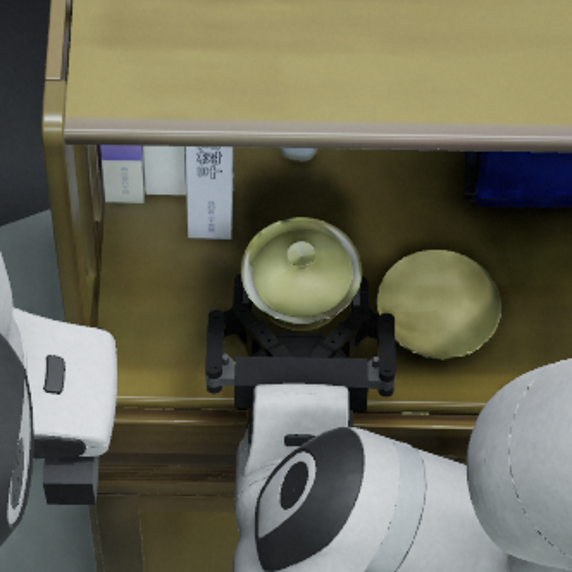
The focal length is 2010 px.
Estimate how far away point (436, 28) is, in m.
1.25
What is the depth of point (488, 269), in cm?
159.5
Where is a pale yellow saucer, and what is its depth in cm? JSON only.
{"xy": [436, 283], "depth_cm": 157.8}
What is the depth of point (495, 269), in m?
1.59
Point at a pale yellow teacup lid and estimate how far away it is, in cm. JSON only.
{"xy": [295, 281], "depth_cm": 147.1}
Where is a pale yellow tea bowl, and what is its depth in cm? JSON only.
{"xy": [286, 224], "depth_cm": 150.6}
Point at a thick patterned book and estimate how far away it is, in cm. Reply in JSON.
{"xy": [200, 180], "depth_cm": 152.8}
